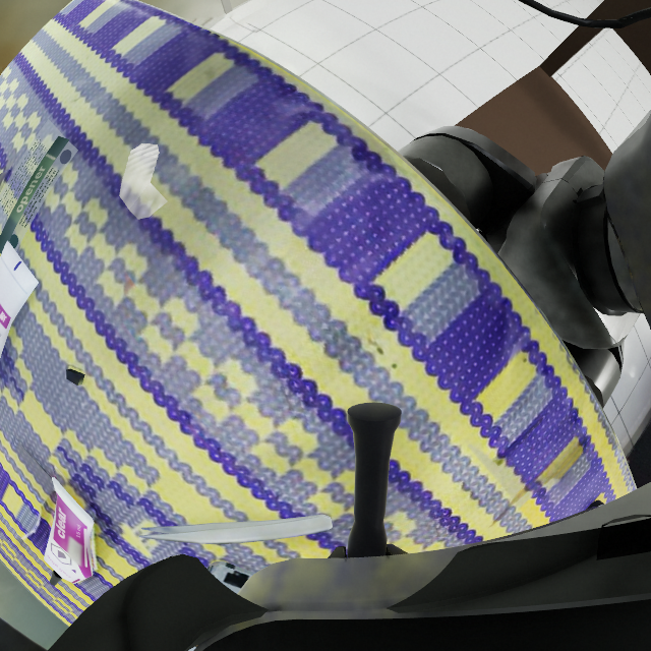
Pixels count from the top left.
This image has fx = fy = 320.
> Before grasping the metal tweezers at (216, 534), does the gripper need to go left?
yes
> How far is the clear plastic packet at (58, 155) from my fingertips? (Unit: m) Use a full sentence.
The clear plastic packet at (58, 155) sits 0.256 meters from the gripper's fingertips.
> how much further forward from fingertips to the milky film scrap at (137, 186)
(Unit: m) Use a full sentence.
For the fingertips to be even with the milky film scrap at (137, 186), the arm must advance 0.041 meters.
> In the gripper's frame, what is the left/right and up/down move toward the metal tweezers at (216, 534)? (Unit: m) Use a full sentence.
The in-plane displacement from the gripper axis to the metal tweezers at (216, 534) amounts to 0.073 meters left and 0.030 meters down.
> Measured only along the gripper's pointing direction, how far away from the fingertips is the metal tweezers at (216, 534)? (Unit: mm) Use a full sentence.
Projected onto the approach axis, the distance from the fingertips to the metal tweezers at (216, 534) comes to 37 millimeters.
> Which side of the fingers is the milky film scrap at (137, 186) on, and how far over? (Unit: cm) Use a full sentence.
The TCP must translate sideways to align with the milky film scrap at (137, 186), by 10.7 centimeters left.
